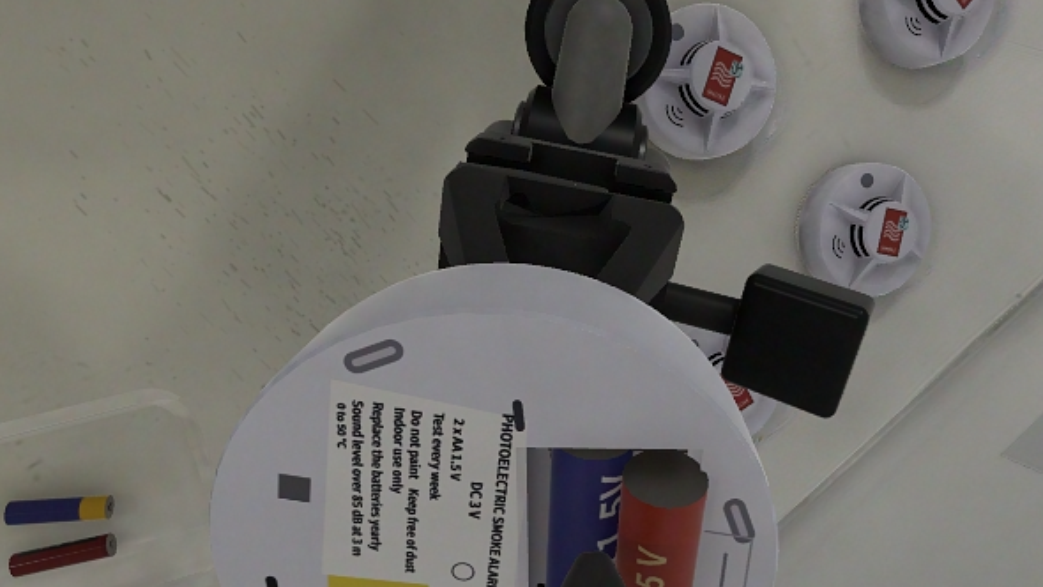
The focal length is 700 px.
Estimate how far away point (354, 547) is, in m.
0.118
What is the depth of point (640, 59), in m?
0.302
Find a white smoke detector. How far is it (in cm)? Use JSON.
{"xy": [867, 246], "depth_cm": 48.5}
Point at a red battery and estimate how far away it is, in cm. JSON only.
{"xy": [83, 547], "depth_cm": 40.4}
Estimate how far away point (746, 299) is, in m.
0.240
